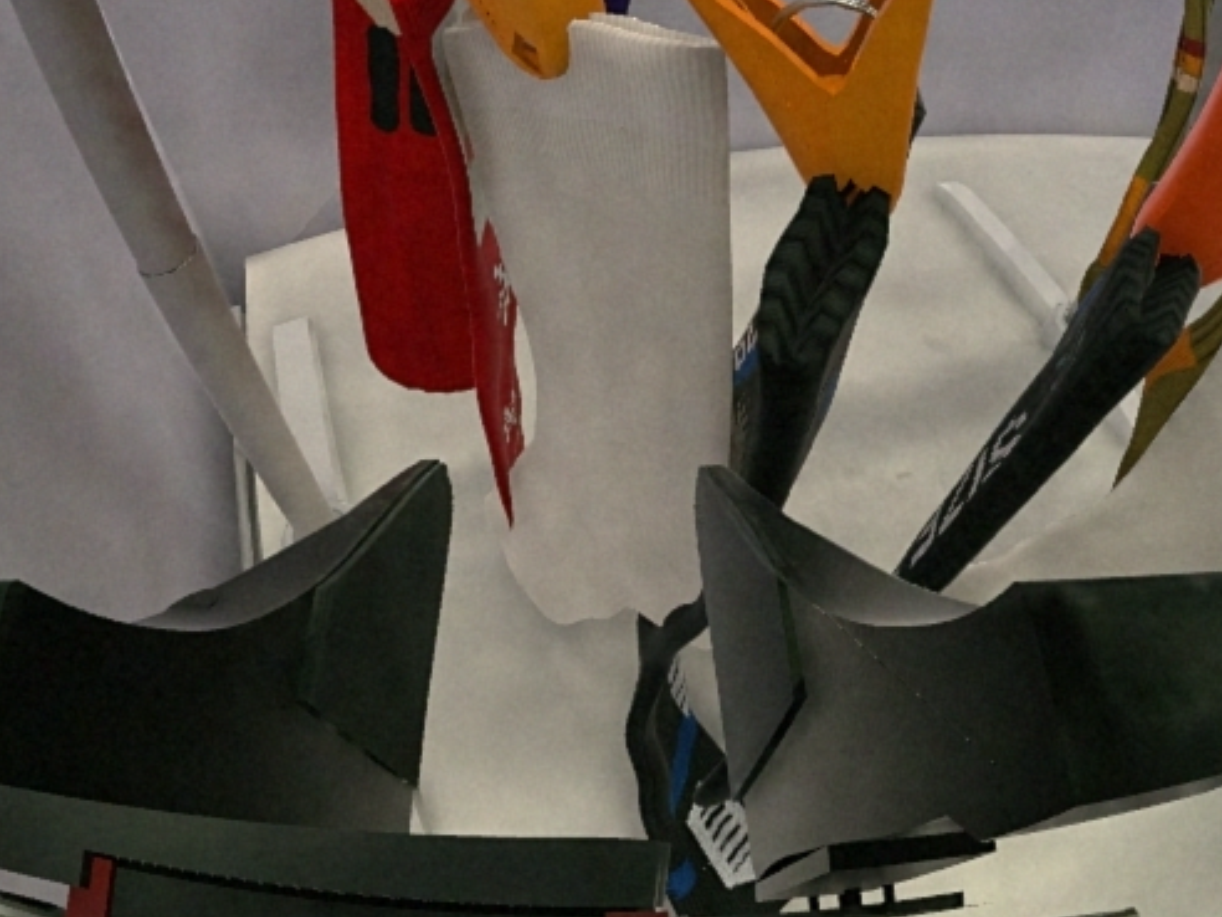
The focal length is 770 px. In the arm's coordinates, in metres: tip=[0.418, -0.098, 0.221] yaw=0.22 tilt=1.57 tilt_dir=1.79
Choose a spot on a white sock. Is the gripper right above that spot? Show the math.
White sock: pixel (656, 341)
Spot straight below the gripper: (581, 757)
Gap right in the picture ≈ 0.019 m
Gap up in the picture ≈ 0.030 m
Picture right, in the arm's axes = (cos(yaw), sin(yaw)) = (cos(0.22), sin(0.22)) = (0.976, 0.218)
Picture up, in the arm's axes = (-sin(yaw), cos(yaw)) = (-0.218, 0.976)
Move = gap right × picture right + gap up × picture up = 0.019 × (0.976, 0.218) + 0.030 × (-0.218, 0.976) = (0.012, 0.033) m
New position = tip + move = (0.418, -0.098) + (0.012, 0.033) = (0.430, -0.065) m
Length of the move = √(0.012² + 0.033²) = 0.035 m
Lined up (within 0.02 m)? 0.035 ≥ 0.02, so no
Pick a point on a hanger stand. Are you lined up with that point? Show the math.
Hanger stand: pixel (122, 170)
Spot straight below the gripper: (581, 757)
Gap right in the picture ≈ -0.130 m
Gap up in the picture ≈ 0.100 m
Picture right, in the arm's axes = (cos(yaw), sin(yaw)) = (cos(0.22), sin(0.22)) = (0.976, 0.218)
Picture up, in the arm's axes = (-sin(yaw), cos(yaw)) = (-0.218, 0.976)
Move = gap right × picture right + gap up × picture up = -0.130 × (0.976, 0.218) + 0.100 × (-0.218, 0.976) = (-0.149, 0.069) m
New position = tip + move = (0.418, -0.098) + (-0.149, 0.069) = (0.269, -0.029) m
Length of the move = √((-0.149)² + 0.069²) = 0.164 m
Lined up (within 0.02 m)? 0.164 ≥ 0.02, so no
